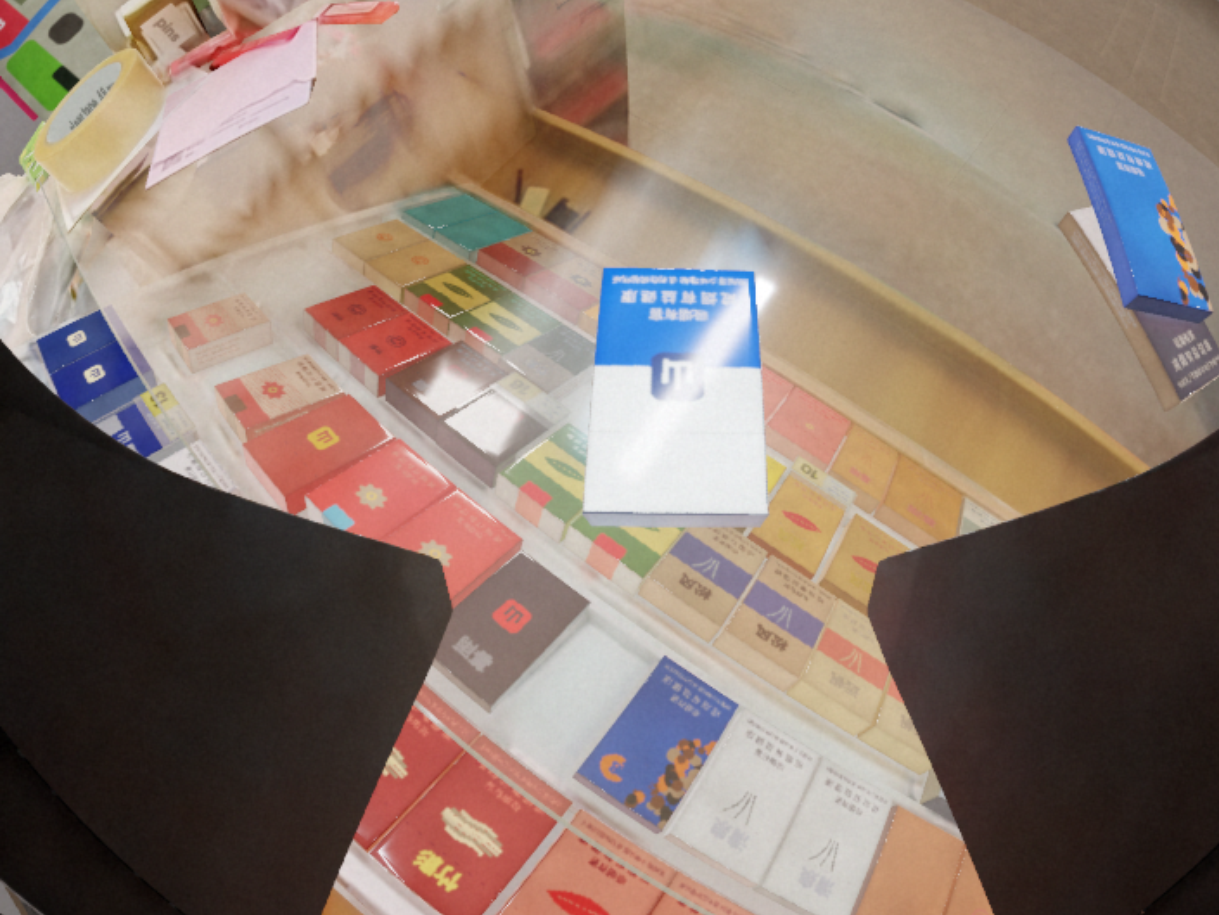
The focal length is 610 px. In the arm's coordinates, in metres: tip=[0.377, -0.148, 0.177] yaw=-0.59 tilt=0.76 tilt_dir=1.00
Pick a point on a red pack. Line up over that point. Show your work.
Red pack: at (440, 836)
Where the gripper would land: (668, 609)
Error right in the image ≈ -0.101 m
Error up in the image ≈ -0.106 m
Image right, in the arm's axes = (cos(yaw), sin(yaw)) = (cos(-0.59), sin(-0.59)) = (0.831, -0.556)
Image up, in the arm's axes = (-sin(yaw), cos(yaw)) = (0.556, 0.831)
Move = error right * image right + error up * image up = -0.101 * (0.831, -0.556) + (-0.106) * (0.556, 0.831) = (-0.143, -0.032) m
Target = tip + move = (0.377, -0.148) + (-0.143, -0.032) = (0.234, -0.180) m
Distance to move = sqrt((-0.143)^2 + (-0.032)^2) = 0.147 m
Already lined up (within 0.02 m)? 0.147 >= 0.02, so no
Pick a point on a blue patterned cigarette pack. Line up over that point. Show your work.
Blue patterned cigarette pack: at (1124, 201)
Where the gripper would land: (668, 609)
Error right in the image ≈ 0.210 m
Error up in the image ≈ 0.159 m
Image right, in the arm's axes = (cos(yaw), sin(yaw)) = (cos(-0.59), sin(-0.59)) = (0.831, -0.556)
Image up, in the arm's axes = (-sin(yaw), cos(yaw)) = (0.556, 0.831)
Move = error right * image right + error up * image up = 0.210 * (0.831, -0.556) + 0.159 * (0.556, 0.831) = (0.263, 0.015) m
Target = tip + move = (0.377, -0.148) + (0.263, 0.015) = (0.640, -0.133) m
Distance to move = sqrt(0.263^2 + 0.015^2) = 0.263 m
Already lined up (within 0.02 m)? 0.263 >= 0.02, so no
